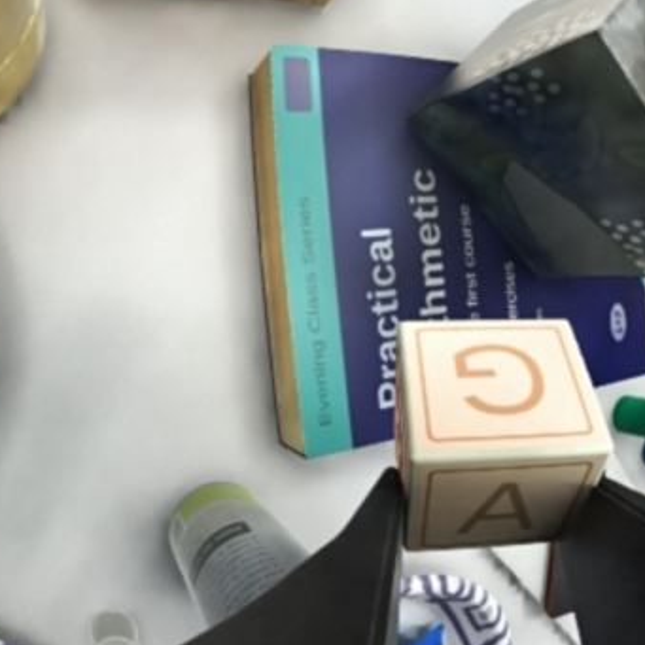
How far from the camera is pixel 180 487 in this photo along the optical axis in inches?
11.28

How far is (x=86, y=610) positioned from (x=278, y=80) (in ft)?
0.893

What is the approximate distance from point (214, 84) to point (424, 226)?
129 mm

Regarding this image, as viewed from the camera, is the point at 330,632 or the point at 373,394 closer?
the point at 330,632

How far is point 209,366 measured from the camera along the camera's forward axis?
0.292 m

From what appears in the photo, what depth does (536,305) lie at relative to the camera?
1.027ft

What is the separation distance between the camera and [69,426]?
26.6 cm

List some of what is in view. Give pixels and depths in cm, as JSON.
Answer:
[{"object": "small wooden block", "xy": [504, 470], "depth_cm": 7.8}, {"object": "silver tissue box", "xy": [570, 154], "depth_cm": 22.0}]

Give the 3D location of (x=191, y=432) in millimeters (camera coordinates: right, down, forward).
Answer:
(-65, 53, 289)

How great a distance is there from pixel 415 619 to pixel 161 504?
17.3cm

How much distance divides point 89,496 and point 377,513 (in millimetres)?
238

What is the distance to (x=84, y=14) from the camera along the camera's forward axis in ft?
0.858

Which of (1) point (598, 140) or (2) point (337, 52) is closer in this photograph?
(1) point (598, 140)

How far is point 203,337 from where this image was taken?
0.290 metres

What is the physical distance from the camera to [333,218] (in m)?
0.270

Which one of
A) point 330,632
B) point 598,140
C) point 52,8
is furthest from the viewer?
point 52,8

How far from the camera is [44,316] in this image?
26.2 centimetres

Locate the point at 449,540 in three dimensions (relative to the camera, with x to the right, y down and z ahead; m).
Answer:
(0.020, 0.036, 0.092)
